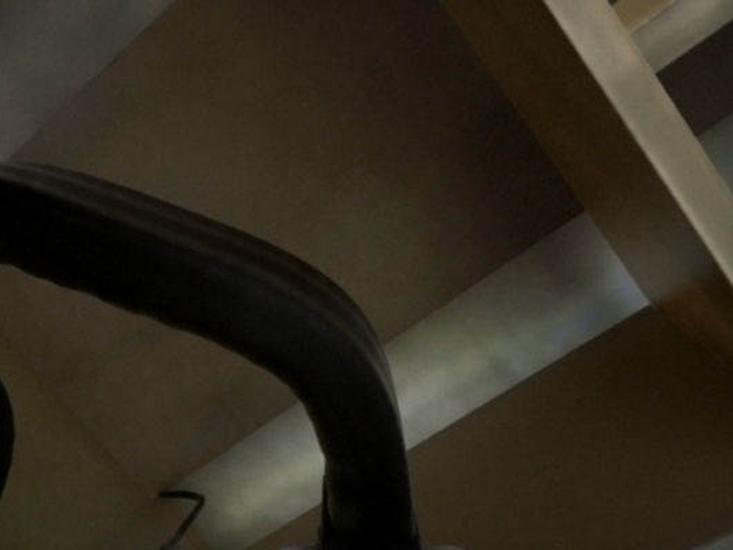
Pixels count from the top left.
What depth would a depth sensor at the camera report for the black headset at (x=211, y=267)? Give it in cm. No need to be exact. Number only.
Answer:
12
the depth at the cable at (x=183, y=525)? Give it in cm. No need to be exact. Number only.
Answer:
44
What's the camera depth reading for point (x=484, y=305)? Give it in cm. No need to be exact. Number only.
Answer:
53
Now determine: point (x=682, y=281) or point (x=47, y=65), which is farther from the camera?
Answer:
point (x=47, y=65)
